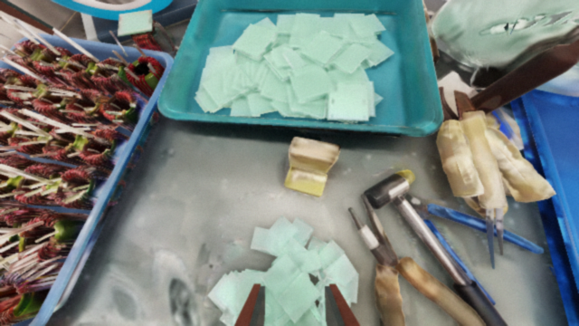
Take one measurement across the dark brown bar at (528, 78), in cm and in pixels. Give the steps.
Physical size ≈ 2.7 cm
Edge pixels: (522, 65), (534, 88)
Size in pixels = √((534 − 522)² + (88 − 65)²) = 26 px
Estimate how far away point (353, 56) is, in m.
0.243
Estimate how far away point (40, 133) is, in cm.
18.8
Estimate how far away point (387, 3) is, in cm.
27.3
